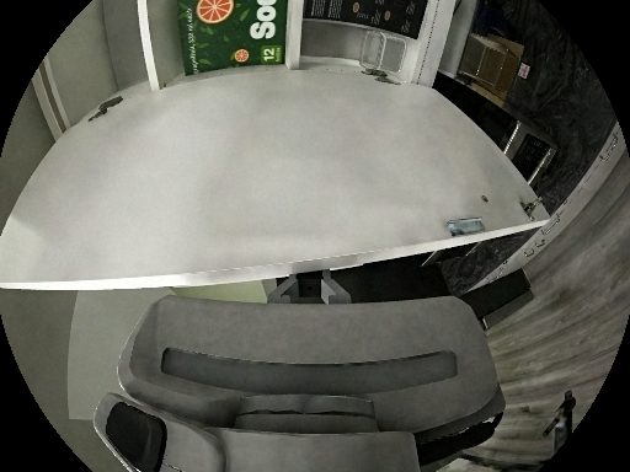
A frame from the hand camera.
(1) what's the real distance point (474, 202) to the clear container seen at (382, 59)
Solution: roughly 0.430 meters
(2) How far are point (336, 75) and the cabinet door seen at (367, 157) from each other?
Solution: roughly 0.269 meters
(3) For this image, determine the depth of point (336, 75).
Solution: roughly 0.345 meters
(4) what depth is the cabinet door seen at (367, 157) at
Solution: roughly 0.202 meters
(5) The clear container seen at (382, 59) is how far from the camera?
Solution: roughly 0.393 meters
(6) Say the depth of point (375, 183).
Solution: roughly 0.183 meters
